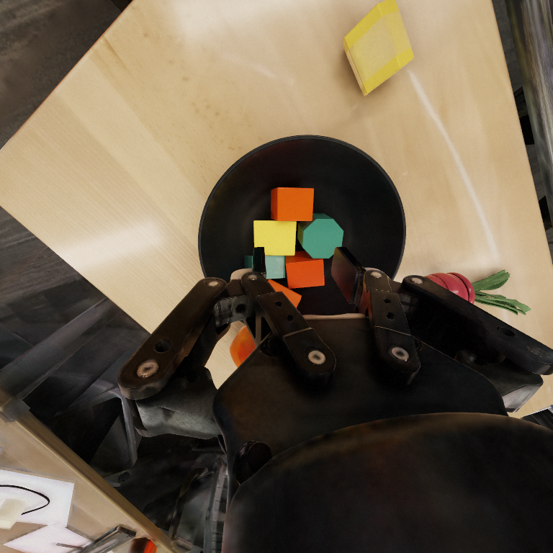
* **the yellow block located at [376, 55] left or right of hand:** right
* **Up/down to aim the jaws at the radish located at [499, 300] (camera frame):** down
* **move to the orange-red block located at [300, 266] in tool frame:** 1.3 cm to the right / 3.1 cm down / 4.9 cm forward
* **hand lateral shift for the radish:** 24.4 cm to the right
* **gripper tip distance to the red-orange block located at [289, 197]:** 6.5 cm
